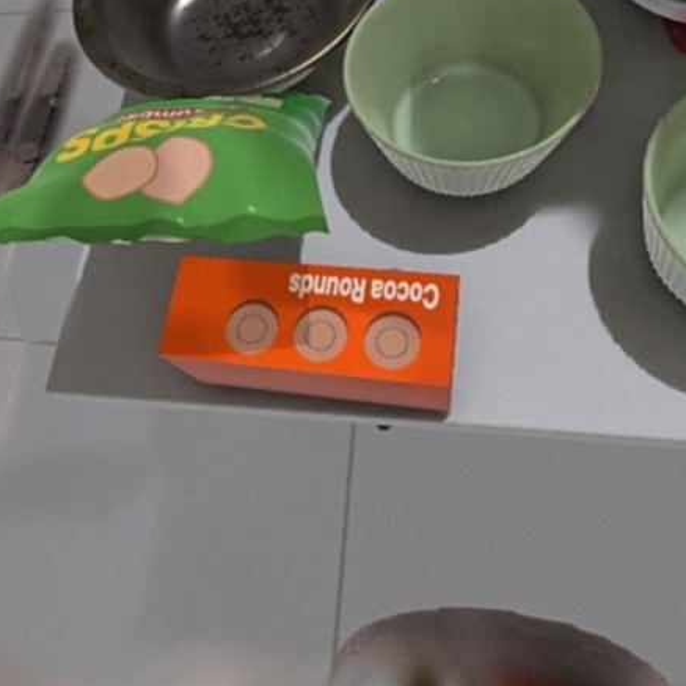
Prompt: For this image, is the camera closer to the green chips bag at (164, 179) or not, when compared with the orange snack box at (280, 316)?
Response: Yes

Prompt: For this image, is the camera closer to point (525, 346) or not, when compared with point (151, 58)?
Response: Yes

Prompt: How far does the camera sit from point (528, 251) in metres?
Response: About 0.327 meters

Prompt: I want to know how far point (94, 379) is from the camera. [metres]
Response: About 0.341 meters

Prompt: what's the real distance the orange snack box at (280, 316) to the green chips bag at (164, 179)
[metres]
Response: About 0.079 meters

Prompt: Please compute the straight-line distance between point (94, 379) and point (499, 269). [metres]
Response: About 0.218 meters

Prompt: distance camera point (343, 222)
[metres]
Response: About 0.346 meters

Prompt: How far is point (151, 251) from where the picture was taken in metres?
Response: About 0.358 meters

